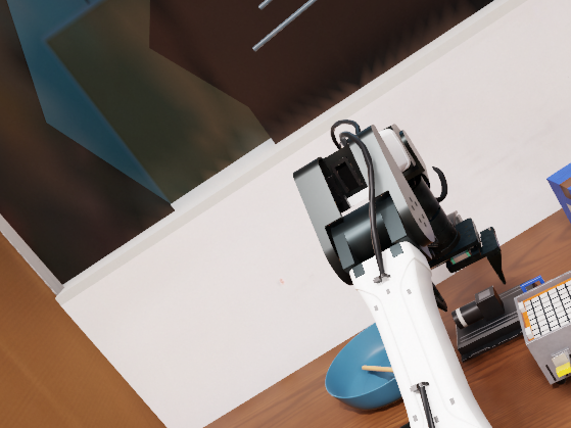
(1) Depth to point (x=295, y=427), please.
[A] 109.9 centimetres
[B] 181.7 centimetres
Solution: A
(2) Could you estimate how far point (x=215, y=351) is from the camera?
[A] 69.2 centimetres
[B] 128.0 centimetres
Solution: B
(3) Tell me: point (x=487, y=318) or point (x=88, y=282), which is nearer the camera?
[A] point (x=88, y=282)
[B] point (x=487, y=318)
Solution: B
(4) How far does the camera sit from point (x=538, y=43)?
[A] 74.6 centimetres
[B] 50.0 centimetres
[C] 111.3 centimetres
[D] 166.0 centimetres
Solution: C
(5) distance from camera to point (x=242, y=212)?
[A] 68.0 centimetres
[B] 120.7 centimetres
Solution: B
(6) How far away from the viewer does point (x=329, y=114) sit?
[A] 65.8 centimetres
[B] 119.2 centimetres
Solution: B
